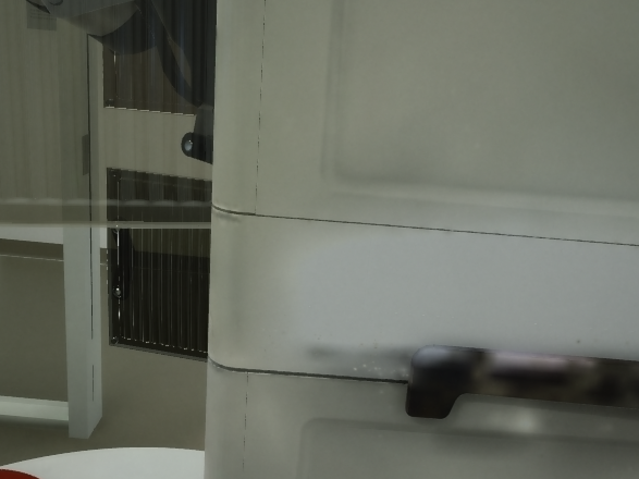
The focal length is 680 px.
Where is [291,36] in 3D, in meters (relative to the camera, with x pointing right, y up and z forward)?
(-0.010, 0.069, 0.233)

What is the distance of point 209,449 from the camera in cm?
28.4

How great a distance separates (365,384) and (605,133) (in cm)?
13.1

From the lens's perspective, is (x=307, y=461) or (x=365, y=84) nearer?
(x=365, y=84)

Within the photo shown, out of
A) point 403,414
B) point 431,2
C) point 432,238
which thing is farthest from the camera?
point 403,414

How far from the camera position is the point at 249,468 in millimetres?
280

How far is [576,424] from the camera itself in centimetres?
27.4

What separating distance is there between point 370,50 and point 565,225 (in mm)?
96

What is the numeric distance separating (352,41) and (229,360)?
12.9cm

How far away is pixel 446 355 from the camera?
0.262 meters

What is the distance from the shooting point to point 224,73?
0.787 feet

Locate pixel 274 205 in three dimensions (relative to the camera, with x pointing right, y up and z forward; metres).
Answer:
(-0.016, 0.013, 0.250)

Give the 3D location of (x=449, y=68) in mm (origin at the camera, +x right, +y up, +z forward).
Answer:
(45, 60, 238)

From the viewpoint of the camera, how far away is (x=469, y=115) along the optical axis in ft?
0.796

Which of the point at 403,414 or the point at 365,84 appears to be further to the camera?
the point at 403,414

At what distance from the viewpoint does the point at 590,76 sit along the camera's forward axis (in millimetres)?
239

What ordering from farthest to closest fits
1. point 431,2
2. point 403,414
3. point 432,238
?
point 403,414 > point 432,238 > point 431,2

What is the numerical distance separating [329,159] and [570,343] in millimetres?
119

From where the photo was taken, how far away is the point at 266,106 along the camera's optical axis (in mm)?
240

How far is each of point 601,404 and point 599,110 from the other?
11.4 centimetres

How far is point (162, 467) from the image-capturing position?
1069 mm

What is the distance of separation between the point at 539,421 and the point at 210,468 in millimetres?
138
